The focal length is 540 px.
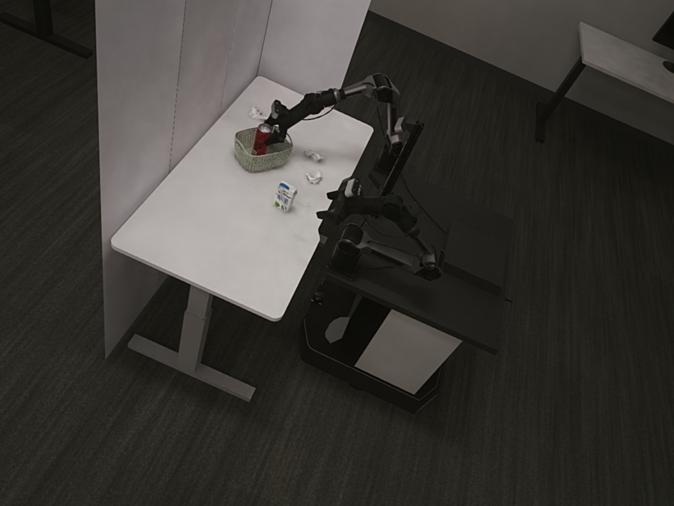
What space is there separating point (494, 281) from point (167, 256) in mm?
1153

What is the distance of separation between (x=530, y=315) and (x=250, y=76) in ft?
6.590

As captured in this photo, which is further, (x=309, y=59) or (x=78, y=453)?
(x=309, y=59)

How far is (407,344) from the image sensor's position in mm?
2151

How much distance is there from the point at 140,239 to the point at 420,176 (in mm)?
2297

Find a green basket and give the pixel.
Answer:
(251,164)

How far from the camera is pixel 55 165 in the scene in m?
2.789

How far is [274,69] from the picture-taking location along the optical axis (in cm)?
246.2

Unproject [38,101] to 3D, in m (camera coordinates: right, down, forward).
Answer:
(-1.679, -0.849, 3.039)

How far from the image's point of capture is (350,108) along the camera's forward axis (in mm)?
3907

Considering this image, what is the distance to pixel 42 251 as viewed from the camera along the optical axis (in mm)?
2456

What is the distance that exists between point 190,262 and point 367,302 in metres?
0.761

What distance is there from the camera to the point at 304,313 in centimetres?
265.8

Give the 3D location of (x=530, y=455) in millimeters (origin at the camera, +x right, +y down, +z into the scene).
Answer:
(904, 946, 2523)

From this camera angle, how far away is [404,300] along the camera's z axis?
6.134 feet

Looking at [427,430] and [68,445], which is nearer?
[68,445]

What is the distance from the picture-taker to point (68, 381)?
2126 mm

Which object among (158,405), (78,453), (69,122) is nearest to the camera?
(78,453)
